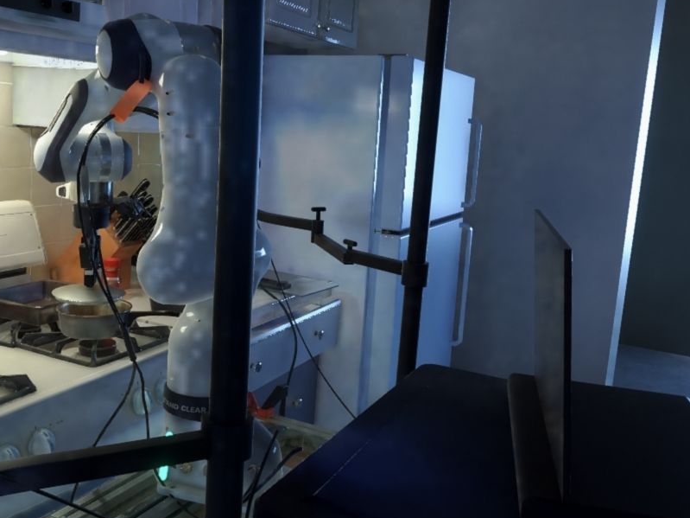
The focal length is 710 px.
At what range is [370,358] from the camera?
7.738 feet

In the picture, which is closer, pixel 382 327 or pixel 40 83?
pixel 40 83

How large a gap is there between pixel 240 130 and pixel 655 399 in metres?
0.727

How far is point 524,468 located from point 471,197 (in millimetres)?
2127

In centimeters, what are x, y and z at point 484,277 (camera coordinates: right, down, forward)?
(60.1, 7.7, 308.8)

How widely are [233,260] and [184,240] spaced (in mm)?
294

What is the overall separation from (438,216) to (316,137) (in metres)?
0.575

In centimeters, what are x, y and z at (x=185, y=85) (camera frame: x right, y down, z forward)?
(-22.4, -24.4, 98.4)

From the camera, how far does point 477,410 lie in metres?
1.020

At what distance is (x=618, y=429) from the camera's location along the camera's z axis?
0.910 metres

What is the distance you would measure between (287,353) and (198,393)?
39.82 inches

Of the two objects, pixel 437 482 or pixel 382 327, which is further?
pixel 382 327

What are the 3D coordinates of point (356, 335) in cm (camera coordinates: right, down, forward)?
(3.6, 24.9, 234.7)

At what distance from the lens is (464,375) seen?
3.874 feet

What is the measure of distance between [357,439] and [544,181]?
224.8 centimetres

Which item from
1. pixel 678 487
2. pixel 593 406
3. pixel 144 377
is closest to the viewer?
pixel 678 487

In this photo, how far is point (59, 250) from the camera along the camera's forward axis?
2077 millimetres

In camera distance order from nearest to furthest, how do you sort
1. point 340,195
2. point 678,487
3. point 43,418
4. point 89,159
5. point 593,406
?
point 678,487, point 593,406, point 43,418, point 89,159, point 340,195

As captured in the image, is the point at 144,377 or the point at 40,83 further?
the point at 40,83

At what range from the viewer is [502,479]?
819 mm

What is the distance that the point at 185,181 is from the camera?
0.992 m

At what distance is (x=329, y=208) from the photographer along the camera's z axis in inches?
91.53

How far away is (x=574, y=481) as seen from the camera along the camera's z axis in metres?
0.760
